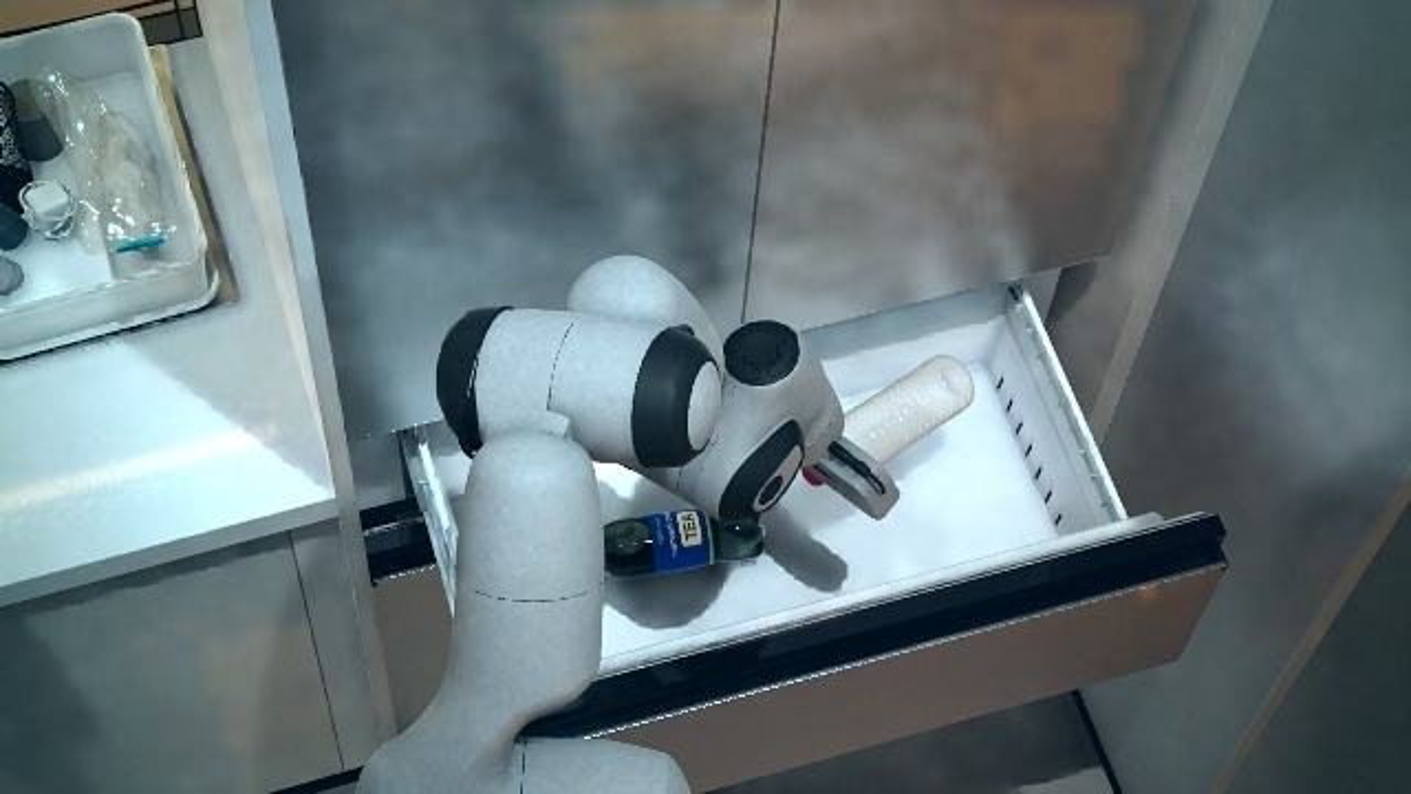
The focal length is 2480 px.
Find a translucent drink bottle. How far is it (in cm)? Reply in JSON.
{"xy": [938, 380], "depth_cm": 251.5}
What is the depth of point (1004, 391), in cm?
274.4
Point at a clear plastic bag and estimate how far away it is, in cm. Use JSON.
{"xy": [117, 190], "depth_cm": 244.3}
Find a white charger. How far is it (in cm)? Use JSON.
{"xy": [58, 206], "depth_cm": 244.5}
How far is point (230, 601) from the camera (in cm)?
254.4
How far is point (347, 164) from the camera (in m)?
2.029
